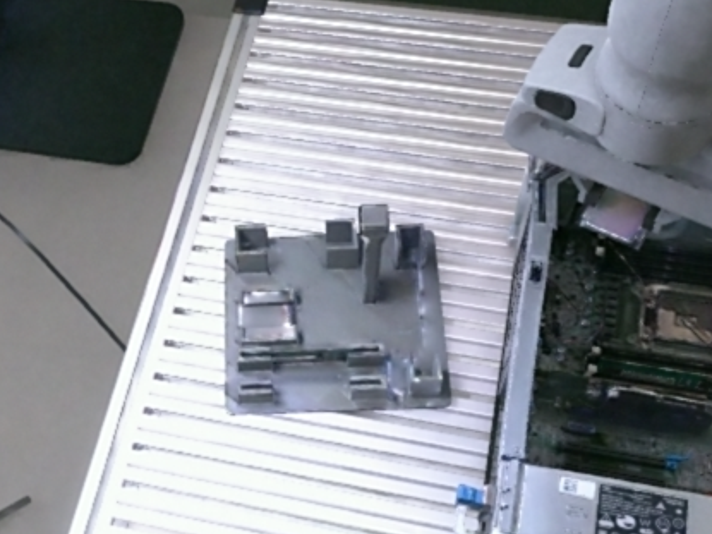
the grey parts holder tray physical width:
22 centimeters
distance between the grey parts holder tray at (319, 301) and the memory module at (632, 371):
31 centimeters
